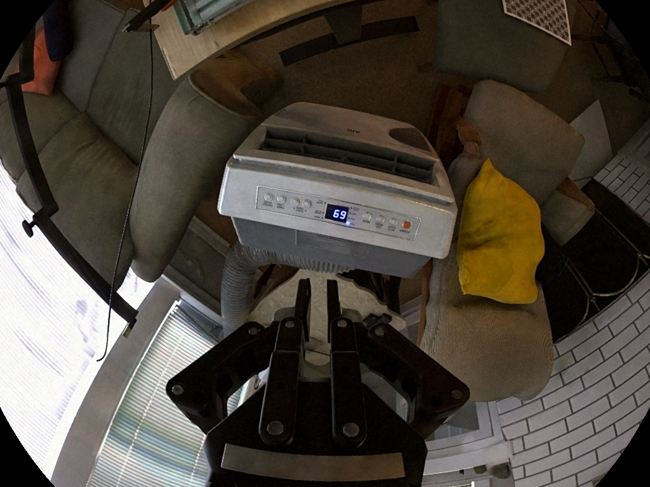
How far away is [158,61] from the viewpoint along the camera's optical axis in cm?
58.2

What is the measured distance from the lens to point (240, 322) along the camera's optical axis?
1028 mm

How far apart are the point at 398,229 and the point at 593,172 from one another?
5.697ft

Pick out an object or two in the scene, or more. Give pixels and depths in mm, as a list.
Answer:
- portable air conditioner (369, 215): 449 mm
- yellow pillow (488, 269): 531 mm
- sofa (228, 85): 573 mm

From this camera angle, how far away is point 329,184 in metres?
0.43

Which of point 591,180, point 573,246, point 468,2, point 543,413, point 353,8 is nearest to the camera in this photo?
point 353,8

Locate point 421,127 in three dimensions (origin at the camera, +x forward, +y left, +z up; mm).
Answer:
(1055, -465, 560)

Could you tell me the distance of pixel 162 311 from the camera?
42.55 inches

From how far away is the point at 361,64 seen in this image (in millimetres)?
921

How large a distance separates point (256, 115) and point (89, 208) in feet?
2.39

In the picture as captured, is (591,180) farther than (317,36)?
Yes

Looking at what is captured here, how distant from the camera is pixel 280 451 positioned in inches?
2.51

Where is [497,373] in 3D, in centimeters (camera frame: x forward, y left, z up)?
(52.9, -49.3, -37.0)

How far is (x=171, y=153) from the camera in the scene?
0.54m

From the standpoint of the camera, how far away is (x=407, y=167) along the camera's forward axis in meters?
0.47

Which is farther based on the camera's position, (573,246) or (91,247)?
(573,246)

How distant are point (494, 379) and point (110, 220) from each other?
137.5 cm

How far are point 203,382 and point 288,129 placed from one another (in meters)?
0.46
